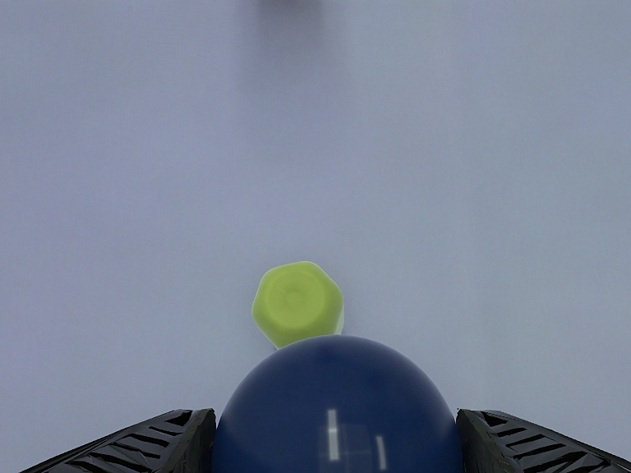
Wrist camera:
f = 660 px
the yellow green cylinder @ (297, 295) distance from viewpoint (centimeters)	14
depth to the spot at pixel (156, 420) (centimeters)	9
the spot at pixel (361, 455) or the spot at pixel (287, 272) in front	spot at pixel (361, 455)
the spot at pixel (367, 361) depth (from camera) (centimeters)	9
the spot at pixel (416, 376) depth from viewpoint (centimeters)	9
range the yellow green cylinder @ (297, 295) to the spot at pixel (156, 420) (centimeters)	6
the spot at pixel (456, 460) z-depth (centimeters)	9
